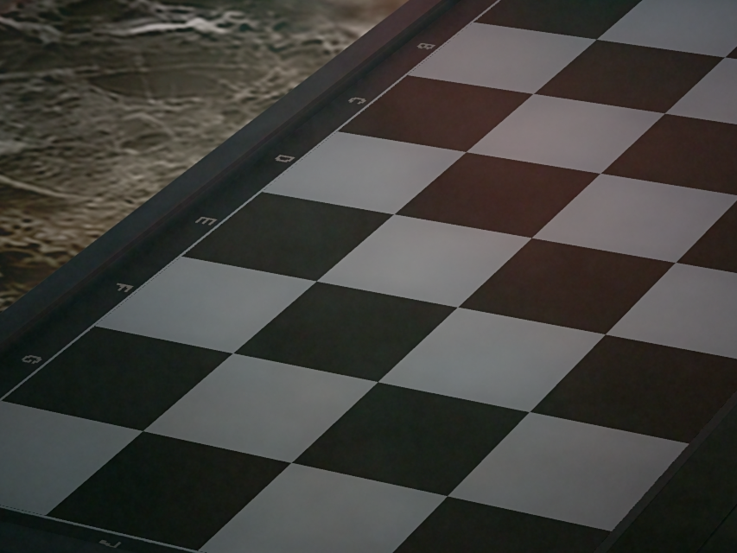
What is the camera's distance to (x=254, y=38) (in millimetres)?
764

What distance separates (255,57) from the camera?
29.70 inches

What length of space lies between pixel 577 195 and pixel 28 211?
147 mm

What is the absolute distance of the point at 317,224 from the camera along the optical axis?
0.59 metres

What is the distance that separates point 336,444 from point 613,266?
0.07m

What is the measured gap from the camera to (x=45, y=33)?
0.78m

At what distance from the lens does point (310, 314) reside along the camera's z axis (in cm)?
55.7

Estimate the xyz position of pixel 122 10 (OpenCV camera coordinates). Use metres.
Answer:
(-0.058, -0.062, 0.786)

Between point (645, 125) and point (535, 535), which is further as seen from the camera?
point (645, 125)

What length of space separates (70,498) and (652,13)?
202 millimetres

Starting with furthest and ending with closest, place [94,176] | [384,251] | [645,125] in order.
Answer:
[94,176] > [645,125] > [384,251]

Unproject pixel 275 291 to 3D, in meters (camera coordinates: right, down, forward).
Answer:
(-0.016, 0.003, 0.566)

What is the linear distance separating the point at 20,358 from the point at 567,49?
14.7cm

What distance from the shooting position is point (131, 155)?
2.336 feet

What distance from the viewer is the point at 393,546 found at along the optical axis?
19.27 inches

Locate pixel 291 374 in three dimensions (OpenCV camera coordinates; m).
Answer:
(-0.012, 0.016, 0.539)

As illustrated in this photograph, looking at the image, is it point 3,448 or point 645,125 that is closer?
point 3,448

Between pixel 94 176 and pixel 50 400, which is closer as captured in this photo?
pixel 50 400

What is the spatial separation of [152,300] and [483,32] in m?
0.12

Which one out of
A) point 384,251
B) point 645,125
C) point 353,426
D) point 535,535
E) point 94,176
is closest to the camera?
point 535,535

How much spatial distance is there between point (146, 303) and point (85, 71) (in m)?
0.20

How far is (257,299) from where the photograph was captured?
1.849ft

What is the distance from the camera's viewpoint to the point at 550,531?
0.49 metres
